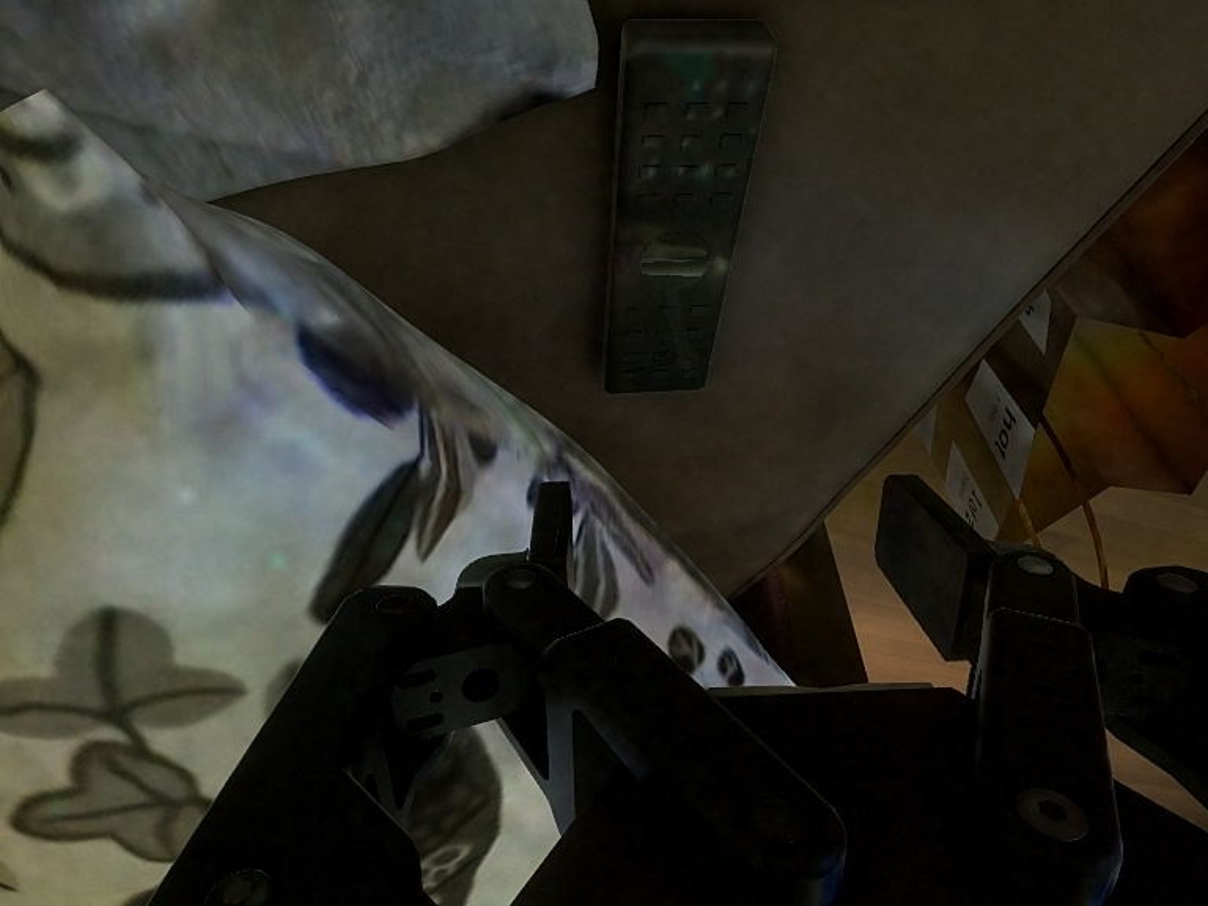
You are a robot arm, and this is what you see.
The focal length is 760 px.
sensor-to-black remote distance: 27.2 cm
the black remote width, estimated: 5.2 cm
